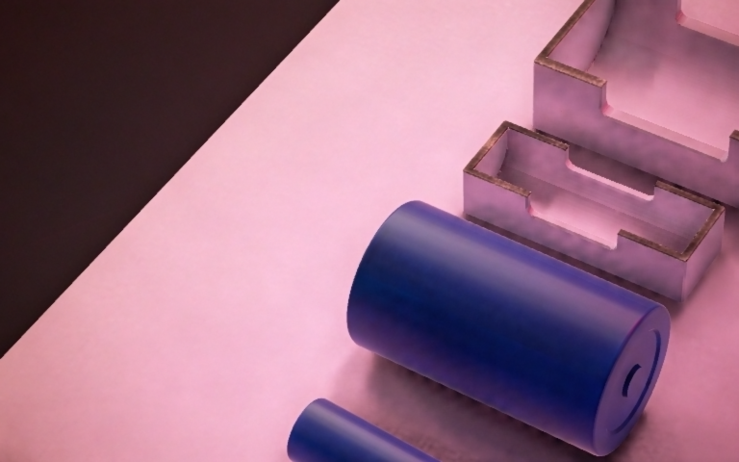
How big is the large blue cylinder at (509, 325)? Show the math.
Physical size ≈ 6.5 cm
Edge pixels: (361, 258), (652, 390)
Size in pixels = √((652 − 361)² + (390 − 258)²) = 320 px
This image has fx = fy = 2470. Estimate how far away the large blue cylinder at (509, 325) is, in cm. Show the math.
Depth = focal length × physical size / size in pixels = 2470 × 6.5 / 320 = 50.2 cm
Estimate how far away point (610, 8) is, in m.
0.578
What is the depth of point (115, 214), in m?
0.563
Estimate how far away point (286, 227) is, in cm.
54.9
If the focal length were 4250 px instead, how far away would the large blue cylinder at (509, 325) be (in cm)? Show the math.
Depth = focal length × physical size / size in pixels = 4250 × 6.5 / 320 = 86.3 cm
